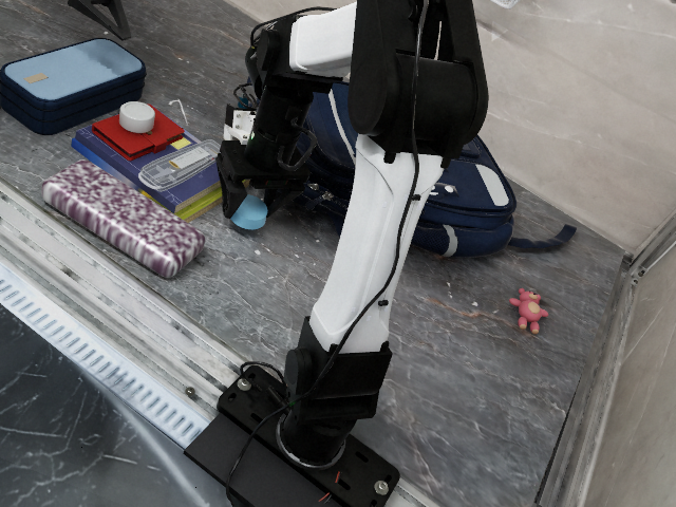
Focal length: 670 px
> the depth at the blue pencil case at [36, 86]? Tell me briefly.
Somewhere near 88.4 cm.
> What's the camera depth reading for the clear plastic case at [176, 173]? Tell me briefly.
Roughly 87.8 cm from the viewpoint.
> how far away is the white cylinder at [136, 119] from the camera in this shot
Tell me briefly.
Roughly 89.4 cm.
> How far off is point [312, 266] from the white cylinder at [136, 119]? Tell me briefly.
Straight line: 30.7 cm.
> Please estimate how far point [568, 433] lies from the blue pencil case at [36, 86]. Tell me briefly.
Estimated: 83.5 cm.
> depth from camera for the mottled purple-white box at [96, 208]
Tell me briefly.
Its depth is about 79.8 cm.
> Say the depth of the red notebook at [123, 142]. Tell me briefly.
About 89.1 cm.
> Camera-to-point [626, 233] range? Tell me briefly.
124.5 cm.
